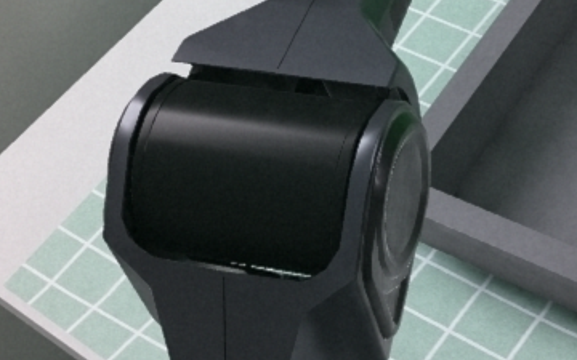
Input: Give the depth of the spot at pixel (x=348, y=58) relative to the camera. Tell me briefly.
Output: Depth: 0.431 m.
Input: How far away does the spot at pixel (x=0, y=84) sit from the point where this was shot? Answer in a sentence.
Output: I'd say 1.316 m.
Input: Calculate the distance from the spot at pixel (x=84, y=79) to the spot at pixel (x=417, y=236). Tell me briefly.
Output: Roughly 0.711 m.
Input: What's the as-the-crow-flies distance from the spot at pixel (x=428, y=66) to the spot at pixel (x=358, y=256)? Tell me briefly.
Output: Somewhere around 0.640 m.
